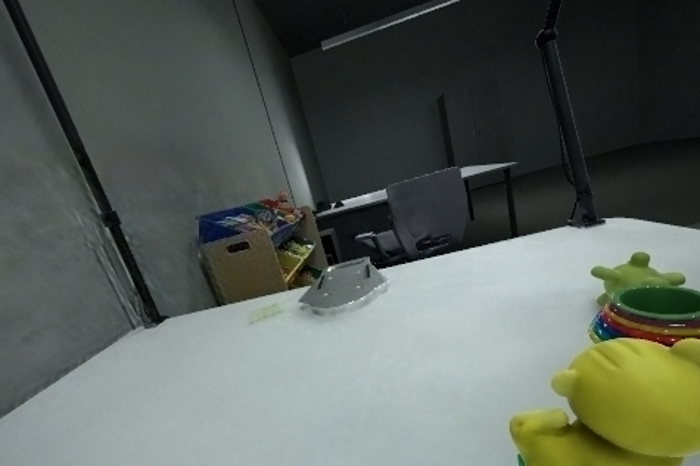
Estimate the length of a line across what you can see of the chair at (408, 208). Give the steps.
Actual size ≈ 42.3 cm
Edges: (401, 181), (422, 256)
Apparent size = √((422 - 401)² + (256 - 181)²) = 78 px
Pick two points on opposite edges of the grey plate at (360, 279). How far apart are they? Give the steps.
Actual size ≈ 18.7 cm
Edges: (299, 299), (385, 278)
Apparent size = √((385 - 299)² + (299 - 278)²) = 89 px
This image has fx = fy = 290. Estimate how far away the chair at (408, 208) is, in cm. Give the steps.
Depth = focal length · actual size / apparent size = 290 · 42.3 / 78 = 157.3 cm
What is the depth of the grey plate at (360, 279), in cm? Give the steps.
Depth = focal length · actual size / apparent size = 290 · 18.7 / 89 = 60.9 cm
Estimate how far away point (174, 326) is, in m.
0.726
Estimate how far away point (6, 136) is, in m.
0.615
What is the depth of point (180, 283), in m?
1.179
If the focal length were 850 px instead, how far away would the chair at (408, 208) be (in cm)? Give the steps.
Depth = focal length · actual size / apparent size = 850 · 42.3 / 78 = 461.0 cm
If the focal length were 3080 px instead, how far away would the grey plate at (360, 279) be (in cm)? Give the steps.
Depth = focal length · actual size / apparent size = 3080 · 18.7 / 89 = 647.1 cm
